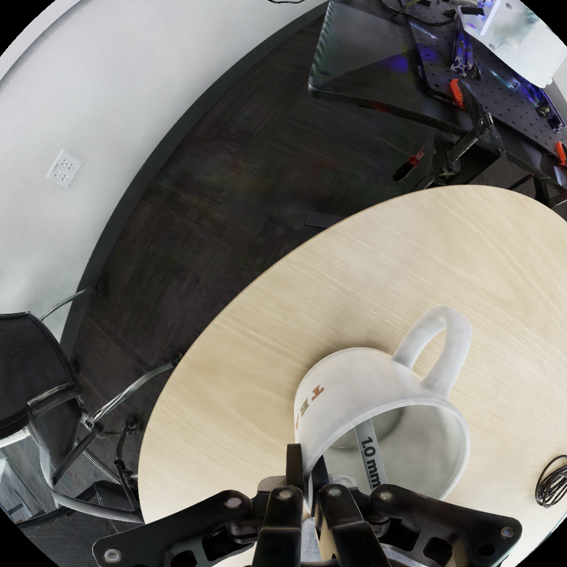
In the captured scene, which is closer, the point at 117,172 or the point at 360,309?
the point at 360,309

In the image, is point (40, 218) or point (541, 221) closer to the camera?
point (541, 221)

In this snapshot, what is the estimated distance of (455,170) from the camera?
241mm

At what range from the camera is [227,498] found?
6.5 cm

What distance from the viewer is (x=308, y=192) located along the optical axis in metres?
0.993

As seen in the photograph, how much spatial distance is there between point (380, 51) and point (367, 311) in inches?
13.39

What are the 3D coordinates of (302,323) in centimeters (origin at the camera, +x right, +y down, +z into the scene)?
(1.6, 3.3, 20.1)

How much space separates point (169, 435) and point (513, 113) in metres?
0.583

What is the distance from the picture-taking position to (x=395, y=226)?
0.670 ft

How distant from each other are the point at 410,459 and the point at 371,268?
15.4 centimetres

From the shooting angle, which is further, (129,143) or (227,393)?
(129,143)

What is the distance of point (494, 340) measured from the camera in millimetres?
187

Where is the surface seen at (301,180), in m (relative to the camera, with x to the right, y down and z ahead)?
(0.076, -0.435, 1.000)

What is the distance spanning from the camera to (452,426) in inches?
3.85

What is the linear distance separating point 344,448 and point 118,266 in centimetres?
121.9

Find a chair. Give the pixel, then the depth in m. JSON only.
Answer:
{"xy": [31, 397], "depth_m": 0.354}

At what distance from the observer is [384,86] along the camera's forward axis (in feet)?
0.686

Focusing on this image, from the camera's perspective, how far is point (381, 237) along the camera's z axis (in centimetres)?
20.4
